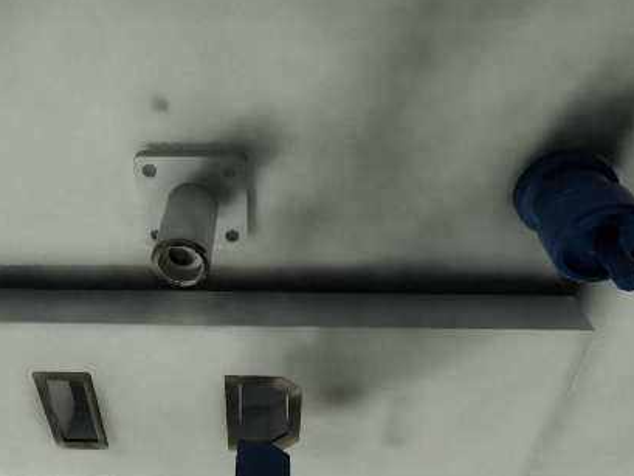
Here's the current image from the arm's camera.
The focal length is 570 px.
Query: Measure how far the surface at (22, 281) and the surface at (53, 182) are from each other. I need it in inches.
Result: It's about 0.9 in.
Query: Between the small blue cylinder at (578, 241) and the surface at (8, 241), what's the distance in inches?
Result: Approximately 3.5 in.
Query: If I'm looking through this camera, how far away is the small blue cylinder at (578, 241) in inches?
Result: 3.3 in, roughly.
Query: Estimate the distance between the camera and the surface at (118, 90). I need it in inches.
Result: Estimated at 3.1 in.
